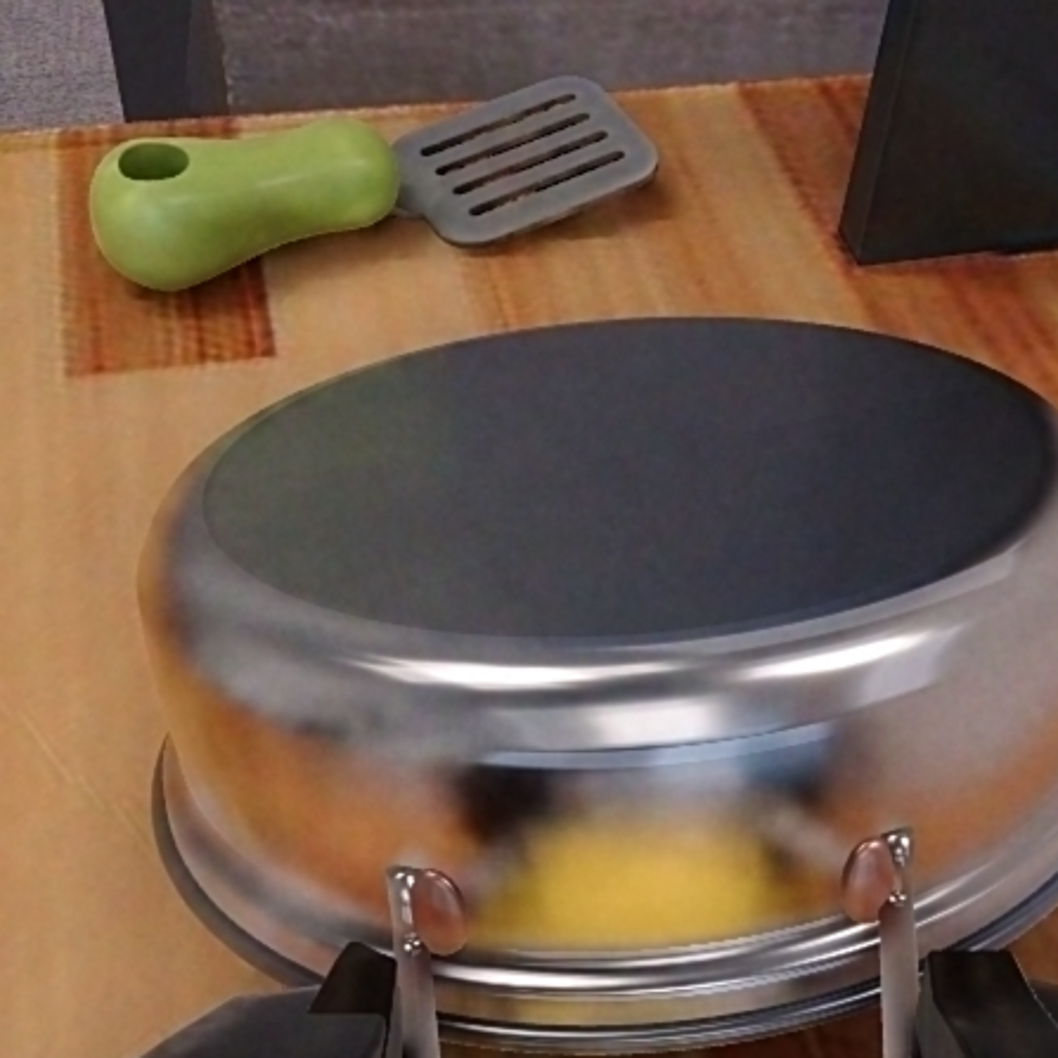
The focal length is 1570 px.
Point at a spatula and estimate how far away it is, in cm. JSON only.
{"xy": [147, 200], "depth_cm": 22.8}
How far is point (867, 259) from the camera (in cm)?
25.9
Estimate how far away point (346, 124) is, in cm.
24.7
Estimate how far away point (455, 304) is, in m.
0.245
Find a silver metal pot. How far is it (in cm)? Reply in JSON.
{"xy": [649, 573], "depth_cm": 12.5}
